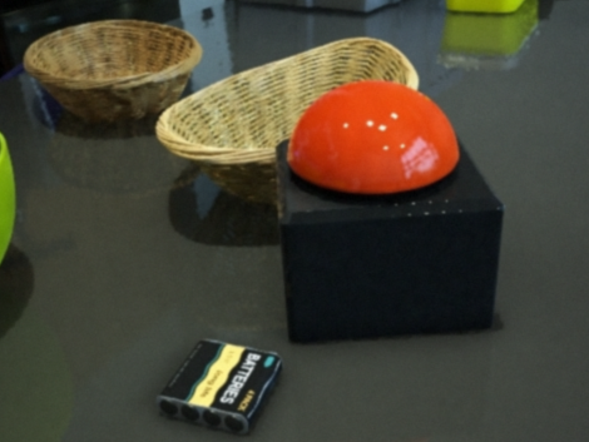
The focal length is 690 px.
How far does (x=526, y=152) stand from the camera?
0.537m

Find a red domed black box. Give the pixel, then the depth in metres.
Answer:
(381,237), 0.322 metres

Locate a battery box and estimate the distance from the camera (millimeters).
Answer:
(228, 403), 303 millimeters

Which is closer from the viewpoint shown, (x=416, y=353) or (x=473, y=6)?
(x=416, y=353)

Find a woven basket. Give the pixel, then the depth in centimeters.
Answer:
(257,179), 43.9 centimeters

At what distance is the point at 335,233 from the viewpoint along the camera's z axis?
32.0cm

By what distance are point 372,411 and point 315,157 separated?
0.389ft

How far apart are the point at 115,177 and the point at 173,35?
243 millimetres

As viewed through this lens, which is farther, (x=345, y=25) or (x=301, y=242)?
(x=345, y=25)

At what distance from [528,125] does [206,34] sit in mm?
501

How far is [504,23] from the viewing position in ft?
2.889

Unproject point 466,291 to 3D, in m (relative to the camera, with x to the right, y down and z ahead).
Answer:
(0.084, 0.034, 0.339)

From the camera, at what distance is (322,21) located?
3.113 ft

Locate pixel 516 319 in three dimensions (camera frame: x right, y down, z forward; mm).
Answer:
(115, 51, 359)

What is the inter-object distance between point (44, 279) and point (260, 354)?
6.51 inches

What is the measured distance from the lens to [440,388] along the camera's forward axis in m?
0.319

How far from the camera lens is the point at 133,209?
493 mm

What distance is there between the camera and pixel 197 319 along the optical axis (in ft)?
1.231

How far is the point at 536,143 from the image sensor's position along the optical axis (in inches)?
21.65
